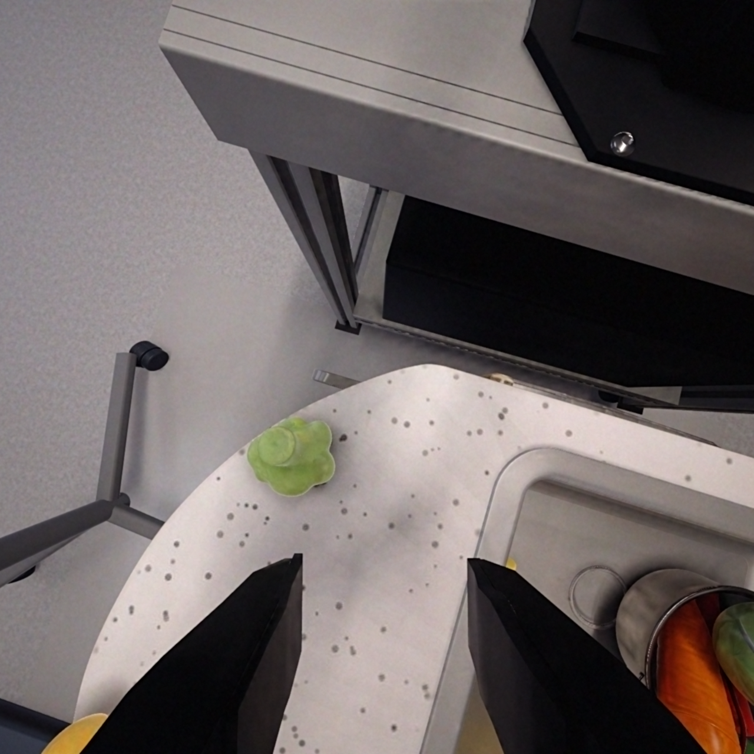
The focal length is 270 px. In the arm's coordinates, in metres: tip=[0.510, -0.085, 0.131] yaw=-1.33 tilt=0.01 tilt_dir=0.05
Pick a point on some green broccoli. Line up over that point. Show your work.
Green broccoli: pixel (284, 445)
Going straight down, the gripper lands at: (381, 509)
Error right in the image ≈ -0.035 m
Error up in the image ≈ 0.039 m
Image right, in the arm's axes = (cos(yaw), sin(yaw)) = (cos(-1.33), sin(-1.33)) = (0.238, -0.971)
Image up, in the arm's axes = (-sin(yaw), cos(yaw)) = (0.971, 0.238)
Move = error right × image right + error up × image up = -0.035 × (0.238, -0.971) + 0.039 × (0.971, 0.238) = (0.030, 0.043) m
New position = tip + move = (0.510, -0.085) + (0.030, 0.043) = (0.540, -0.042) m
Distance to move = √(0.030² + 0.043²) = 0.052 m
Lined up before the move (within 0.02 m)? 0.052 ≥ 0.02, so no
